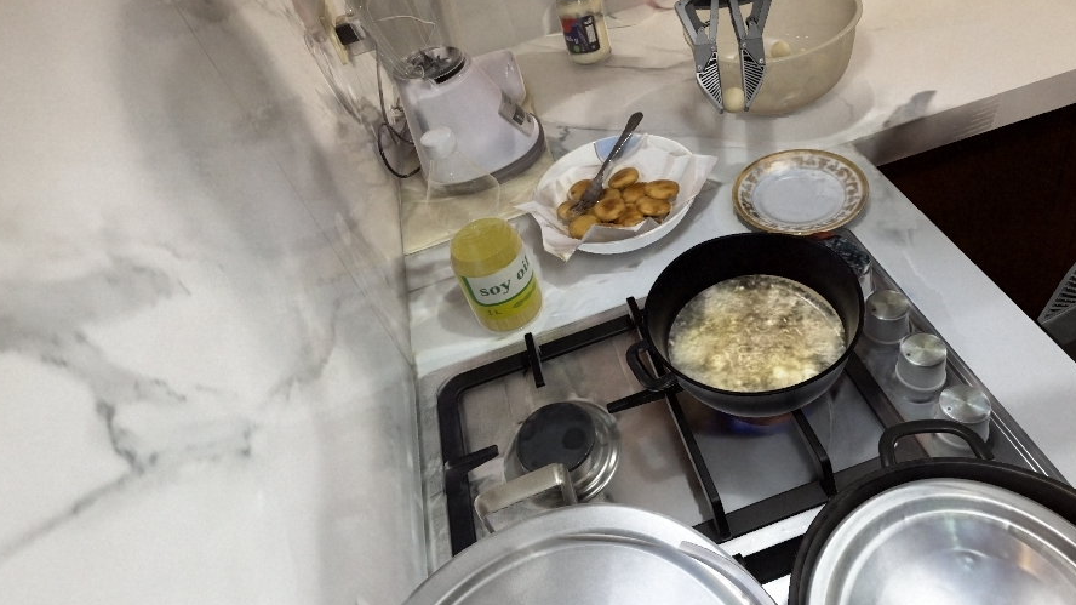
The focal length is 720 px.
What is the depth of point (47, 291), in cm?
29.4
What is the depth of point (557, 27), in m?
1.344
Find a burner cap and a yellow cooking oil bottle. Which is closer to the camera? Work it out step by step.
Burner cap: at (561, 435), depth: about 65.2 cm
Yellow cooking oil bottle: at (519, 300), depth: about 76.8 cm
Compare the depths: 65.2 < 76.8
Closer: burner cap
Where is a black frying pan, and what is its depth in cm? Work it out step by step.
Position in the image: (753, 326)
Edge pixels: (652, 285), (855, 345)
Size in pixels = sqrt((855 - 652)^2 + (345 - 285)^2) = 212 px
Actual size: about 17.9 cm
Depth = focal length * actual size / size in pixels = 720 * 17.9 / 212 = 60.8 cm
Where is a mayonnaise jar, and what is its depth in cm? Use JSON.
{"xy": [584, 10], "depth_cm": 115.6}
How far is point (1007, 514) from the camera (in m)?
0.445
